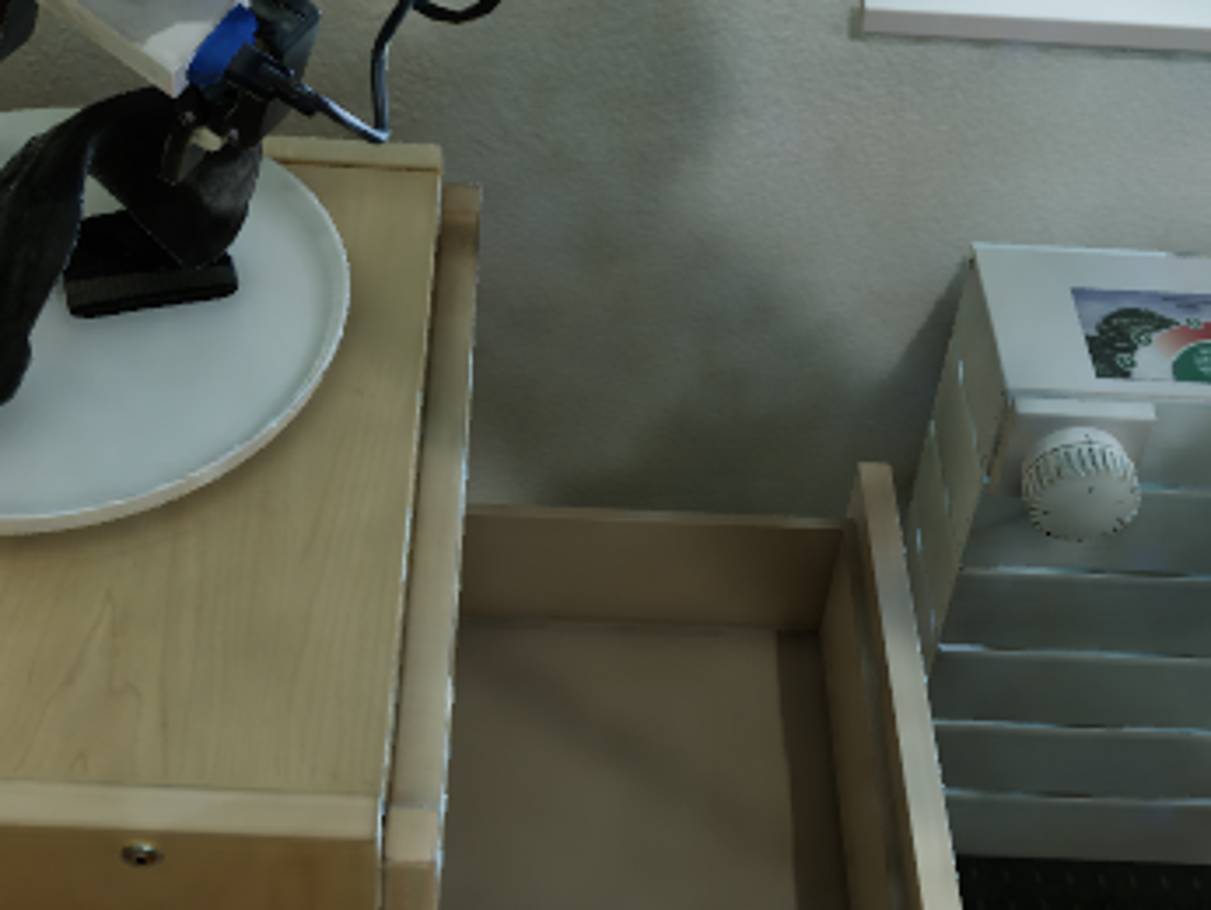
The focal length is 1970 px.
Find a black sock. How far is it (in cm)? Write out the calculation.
Position in the image: (145, 257)
Edges: (20, 150), (104, 318)
Span in the image = √((104 − 20)² + (318 − 150)²) = 188 px
Actual span ≈ 8.4 cm
Distance = focal length × actual span / span in the image = 1970 × 8.4 / 188 = 88.0 cm
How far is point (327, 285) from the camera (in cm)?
88.0
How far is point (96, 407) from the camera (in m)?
0.816
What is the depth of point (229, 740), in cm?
70.6
